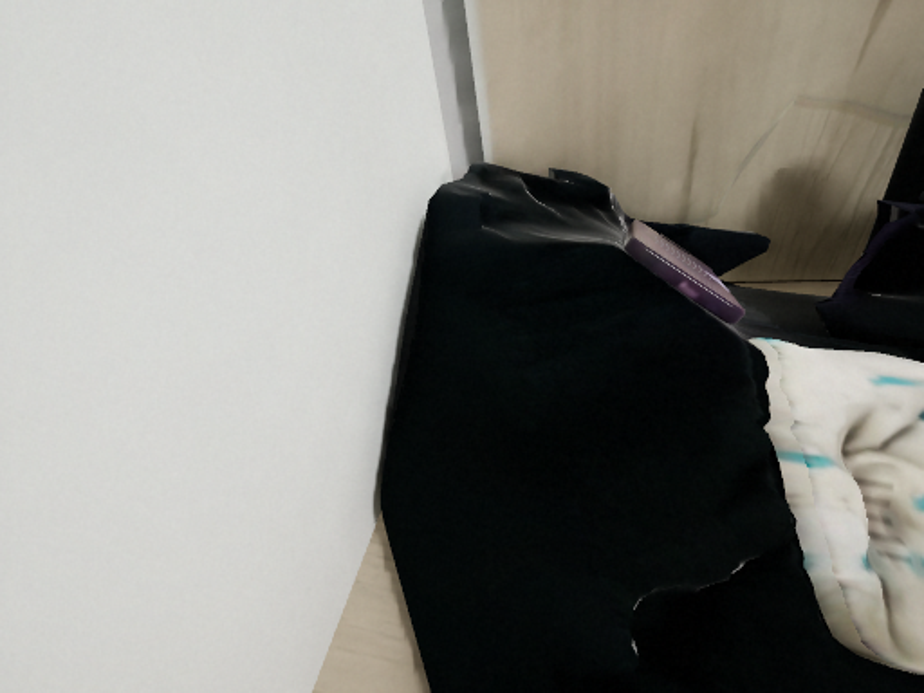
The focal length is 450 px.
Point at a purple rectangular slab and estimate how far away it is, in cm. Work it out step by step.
Pixel: (675, 269)
Opposite edges: (628, 231), (745, 315)
Span in pixels = √((745 - 628)² + (315 - 231)²) = 144 px
Physical span ≈ 7.9 cm
Depth = focal length × physical span / span in pixels = 450 × 7.9 / 144 = 24.7 cm
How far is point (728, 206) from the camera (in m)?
0.379
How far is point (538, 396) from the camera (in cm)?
25.1
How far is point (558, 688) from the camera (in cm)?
18.8
